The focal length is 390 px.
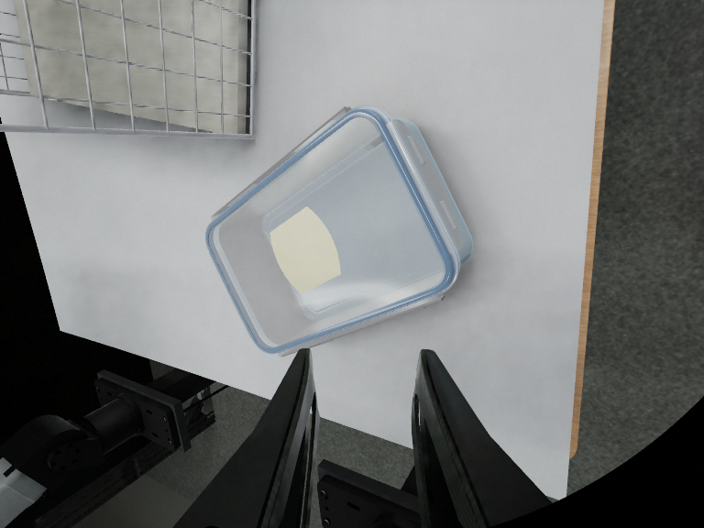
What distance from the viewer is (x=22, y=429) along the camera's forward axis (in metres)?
0.505

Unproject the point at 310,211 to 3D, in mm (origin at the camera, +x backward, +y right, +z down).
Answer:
(-256, -28, -35)

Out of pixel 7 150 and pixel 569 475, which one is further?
pixel 7 150

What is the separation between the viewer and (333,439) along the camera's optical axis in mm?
1351

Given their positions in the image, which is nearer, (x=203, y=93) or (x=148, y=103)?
(x=203, y=93)

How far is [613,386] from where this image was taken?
83.8 centimetres

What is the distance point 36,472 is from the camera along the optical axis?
0.470 meters

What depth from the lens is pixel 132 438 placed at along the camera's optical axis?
1.537 meters

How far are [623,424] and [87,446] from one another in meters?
1.011

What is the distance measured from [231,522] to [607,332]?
946mm

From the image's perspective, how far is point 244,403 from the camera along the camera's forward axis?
61.98 inches

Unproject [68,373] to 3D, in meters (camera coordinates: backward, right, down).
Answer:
(-1.311, -0.964, 0.372)

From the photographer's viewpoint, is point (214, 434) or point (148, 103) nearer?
point (148, 103)

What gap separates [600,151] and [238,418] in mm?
1680

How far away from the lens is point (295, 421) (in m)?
0.083

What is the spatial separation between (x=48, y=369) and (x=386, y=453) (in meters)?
1.126

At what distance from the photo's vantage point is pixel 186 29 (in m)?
0.340
